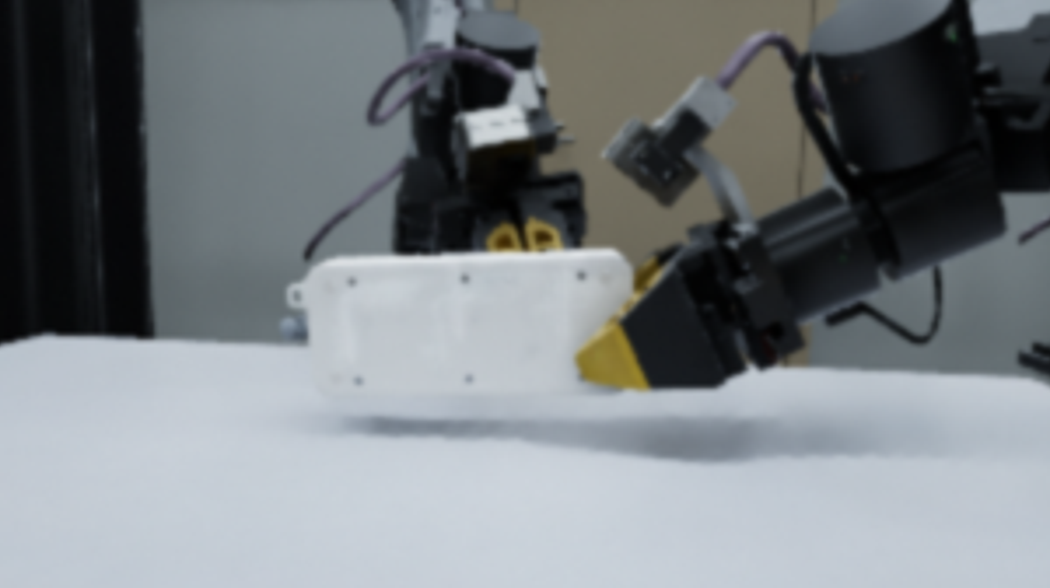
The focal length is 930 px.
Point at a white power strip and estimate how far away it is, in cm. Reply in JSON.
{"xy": [369, 348], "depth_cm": 47.8}
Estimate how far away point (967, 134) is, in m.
0.399
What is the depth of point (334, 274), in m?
0.471
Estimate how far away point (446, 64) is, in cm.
71.0
